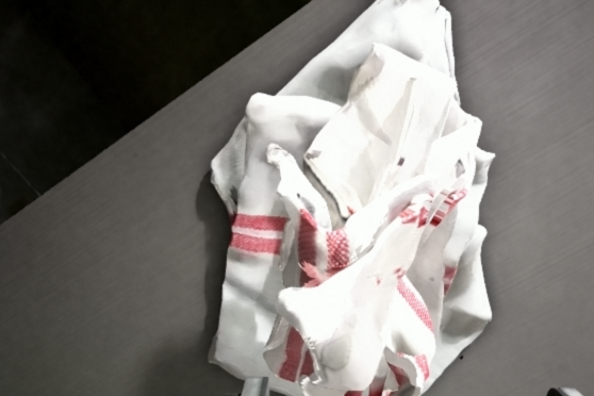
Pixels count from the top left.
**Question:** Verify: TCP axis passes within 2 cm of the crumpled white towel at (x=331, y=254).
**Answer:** no

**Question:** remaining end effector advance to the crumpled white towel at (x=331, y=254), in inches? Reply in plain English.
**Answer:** Measured along the approach axis, the fingertips are short of the crumpled white towel at (x=331, y=254) by 2.4 in.

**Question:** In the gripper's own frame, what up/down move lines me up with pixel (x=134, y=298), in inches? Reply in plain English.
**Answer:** For the arm to point straight at pixel (x=134, y=298), its up/down shift in the gripper frame is 0.9 in down.

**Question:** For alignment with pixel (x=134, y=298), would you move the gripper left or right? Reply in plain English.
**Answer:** With the gripper as reference, pixel (x=134, y=298) sits to the left.

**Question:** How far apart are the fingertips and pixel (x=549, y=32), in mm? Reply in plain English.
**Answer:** Pixel (x=549, y=32) lies roughly 226 mm from the fingertips.

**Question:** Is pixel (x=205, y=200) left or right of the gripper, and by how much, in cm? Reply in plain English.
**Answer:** Measured sideways from the fingers, the position of pixel (x=205, y=200) is 9.5 cm left.

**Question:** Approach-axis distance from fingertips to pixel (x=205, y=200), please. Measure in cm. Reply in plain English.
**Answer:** Measured along the approach axis, the fingertips are short of pixel (x=205, y=200) by 16.8 cm.

